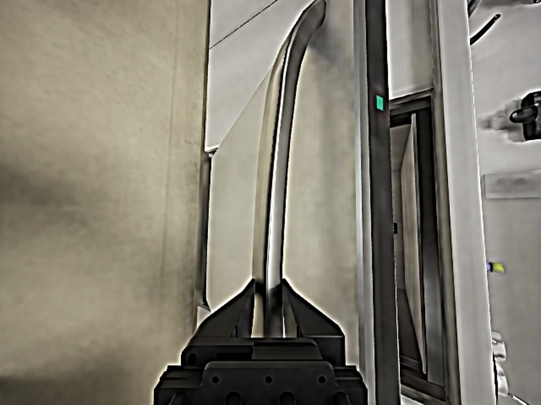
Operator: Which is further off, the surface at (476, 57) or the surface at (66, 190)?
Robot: It would be the surface at (476, 57).
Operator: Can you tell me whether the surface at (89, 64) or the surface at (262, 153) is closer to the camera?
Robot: The surface at (262, 153), it seems.
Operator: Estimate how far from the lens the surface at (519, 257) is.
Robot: I'd estimate 689 mm.
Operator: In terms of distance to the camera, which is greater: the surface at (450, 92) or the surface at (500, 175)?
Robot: My answer is the surface at (500, 175).
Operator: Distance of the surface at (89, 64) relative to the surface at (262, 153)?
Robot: It comes to 741 mm.
